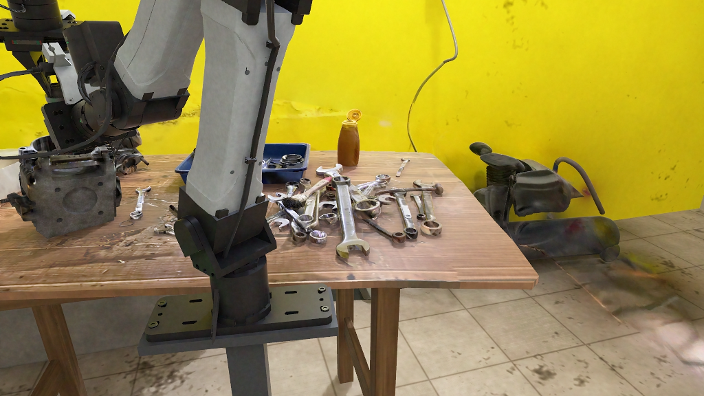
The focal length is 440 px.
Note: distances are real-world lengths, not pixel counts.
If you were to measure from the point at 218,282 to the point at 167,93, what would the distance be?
0.690 ft

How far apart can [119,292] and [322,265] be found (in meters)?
0.273

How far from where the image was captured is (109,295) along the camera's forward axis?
581mm

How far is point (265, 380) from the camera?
0.516 metres

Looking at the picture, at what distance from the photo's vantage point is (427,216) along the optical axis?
0.773 meters

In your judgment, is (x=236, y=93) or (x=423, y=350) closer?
(x=236, y=93)

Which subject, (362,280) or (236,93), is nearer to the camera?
(236,93)

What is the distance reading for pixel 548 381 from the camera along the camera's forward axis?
1375 millimetres

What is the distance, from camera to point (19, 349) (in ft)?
4.646

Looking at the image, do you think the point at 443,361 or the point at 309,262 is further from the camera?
the point at 443,361

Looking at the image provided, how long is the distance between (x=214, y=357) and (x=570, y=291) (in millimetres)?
1446

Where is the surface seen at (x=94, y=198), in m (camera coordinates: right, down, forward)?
(-0.429, 0.001, 0.725)

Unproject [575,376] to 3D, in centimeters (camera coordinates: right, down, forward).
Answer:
(71.8, 57.2, 139.7)

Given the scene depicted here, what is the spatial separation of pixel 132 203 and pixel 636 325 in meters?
1.753

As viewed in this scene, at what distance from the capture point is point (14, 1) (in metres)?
0.558

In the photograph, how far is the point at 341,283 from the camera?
60.0cm

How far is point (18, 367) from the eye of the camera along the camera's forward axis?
56.49 inches
